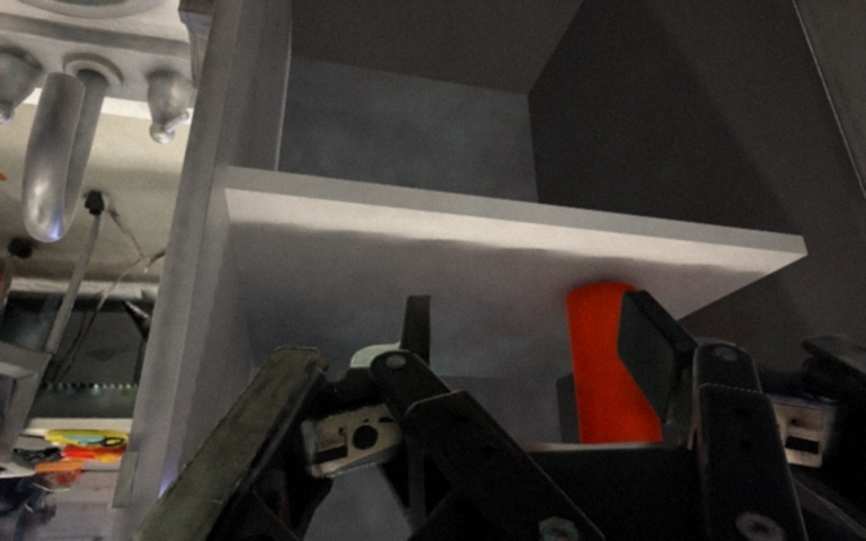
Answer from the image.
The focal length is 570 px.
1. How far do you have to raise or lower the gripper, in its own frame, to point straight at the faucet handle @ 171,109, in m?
0.038 m up
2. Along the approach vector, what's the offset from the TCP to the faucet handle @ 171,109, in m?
about 0.270 m
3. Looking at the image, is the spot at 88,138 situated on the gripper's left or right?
left
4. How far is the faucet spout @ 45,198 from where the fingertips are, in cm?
about 27.4 cm
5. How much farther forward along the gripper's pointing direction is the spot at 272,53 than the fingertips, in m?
about 0.194 m
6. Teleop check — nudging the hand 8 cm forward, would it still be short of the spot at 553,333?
yes
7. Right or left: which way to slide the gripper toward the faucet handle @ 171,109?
left
